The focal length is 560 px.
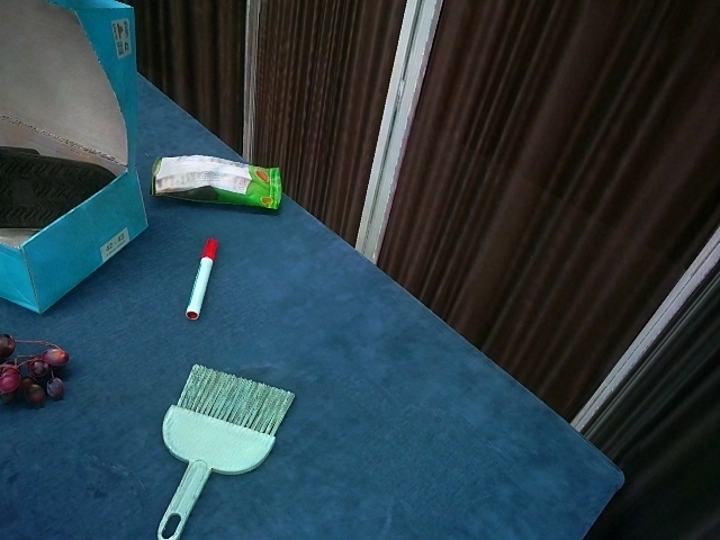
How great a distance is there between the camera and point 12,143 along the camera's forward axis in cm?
79.8

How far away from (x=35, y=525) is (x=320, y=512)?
25.5 centimetres

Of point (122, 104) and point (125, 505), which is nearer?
point (125, 505)

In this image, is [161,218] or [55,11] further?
[161,218]

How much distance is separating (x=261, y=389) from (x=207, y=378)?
0.062 m

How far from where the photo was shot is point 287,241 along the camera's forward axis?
0.832 m

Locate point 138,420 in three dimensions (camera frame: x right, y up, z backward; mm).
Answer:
(-232, -157, -588)

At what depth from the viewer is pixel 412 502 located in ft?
1.870

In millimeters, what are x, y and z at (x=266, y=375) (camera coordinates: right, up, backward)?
(-109, -123, -654)

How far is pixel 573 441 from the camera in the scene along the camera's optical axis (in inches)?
25.77

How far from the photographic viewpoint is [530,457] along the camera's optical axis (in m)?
0.630

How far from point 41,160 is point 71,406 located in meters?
0.329

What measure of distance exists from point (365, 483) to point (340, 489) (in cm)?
2.7

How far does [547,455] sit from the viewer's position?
63.6 cm

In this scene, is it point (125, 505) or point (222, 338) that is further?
point (222, 338)

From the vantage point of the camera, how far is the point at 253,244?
0.815m

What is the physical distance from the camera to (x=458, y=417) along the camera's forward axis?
653 millimetres
